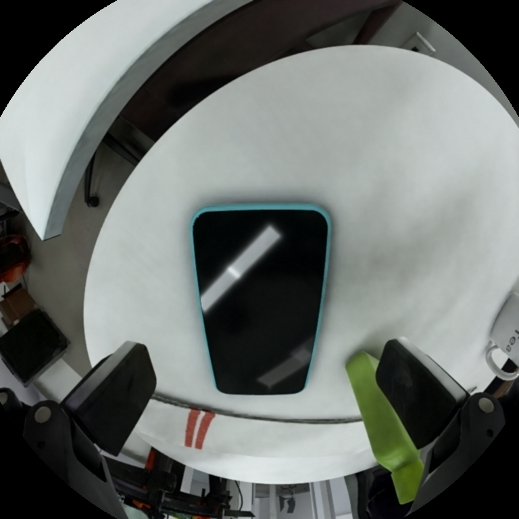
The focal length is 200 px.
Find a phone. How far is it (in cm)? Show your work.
Location: (256, 319)
Edges: (197, 299), (323, 299)
Size in the image = 323 − 197 = 126 px
Real size ≈ 6.9 cm
Distance = focal length × real size / size in the image = 200 × 6.9 / 126 = 11.0 cm
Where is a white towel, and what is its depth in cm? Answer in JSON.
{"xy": [161, 413], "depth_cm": 16.2}
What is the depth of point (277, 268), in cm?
10.0
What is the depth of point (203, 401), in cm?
15.5
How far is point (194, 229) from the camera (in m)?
0.094
